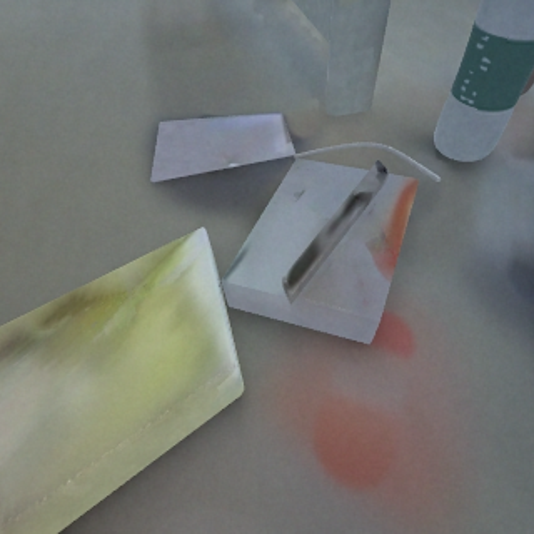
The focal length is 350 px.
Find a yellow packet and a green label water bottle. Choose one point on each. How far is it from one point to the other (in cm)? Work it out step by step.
Yellow packet: pixel (35, 426), depth ≈ 18.0 cm
Green label water bottle: pixel (529, 29), depth ≈ 26.1 cm
Offset across the image ≈ 40.6 cm
Depth offset = 26.1 - 18.0 = 8.1 cm
Total distance = √(offset across the image² + depth offset²) = √(40.6² + 8.1²) = 41.4 cm
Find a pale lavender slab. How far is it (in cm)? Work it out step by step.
Position in the image: (202, 147)
Edges: (155, 152), (286, 128)
Apparent size = √((286 - 155)² + (152 - 128)²) = 133 px
True size ≈ 15.2 cm
Distance from the camera = focal length × true size / apparent size = 350 × 15.2 / 133 = 40.0 cm
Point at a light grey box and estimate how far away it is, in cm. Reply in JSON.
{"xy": [336, 299], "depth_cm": 23.0}
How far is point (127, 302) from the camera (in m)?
0.223
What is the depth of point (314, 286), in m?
0.237
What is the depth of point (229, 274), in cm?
24.5
